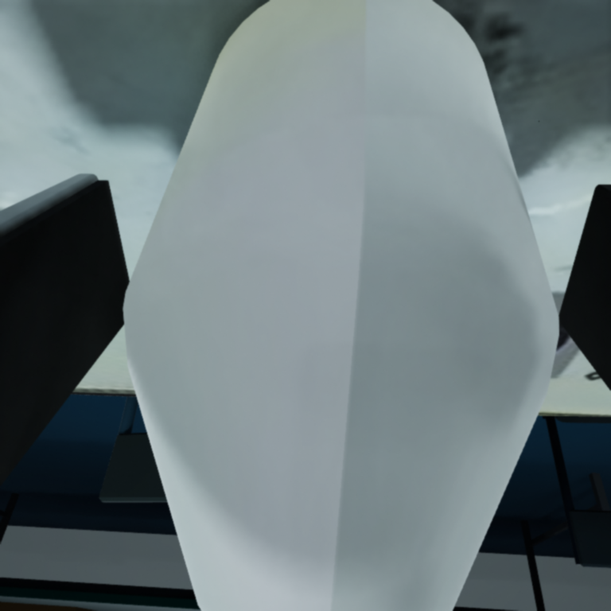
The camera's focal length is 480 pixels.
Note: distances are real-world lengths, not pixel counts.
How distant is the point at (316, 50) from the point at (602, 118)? 9.3 cm.
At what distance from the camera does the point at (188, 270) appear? 6.2 cm.
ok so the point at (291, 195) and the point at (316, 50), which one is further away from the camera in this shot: The point at (316, 50).
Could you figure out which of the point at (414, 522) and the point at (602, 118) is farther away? The point at (602, 118).
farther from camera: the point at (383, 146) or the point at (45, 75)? The point at (45, 75).
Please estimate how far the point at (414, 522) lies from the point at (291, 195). 4.1 cm.
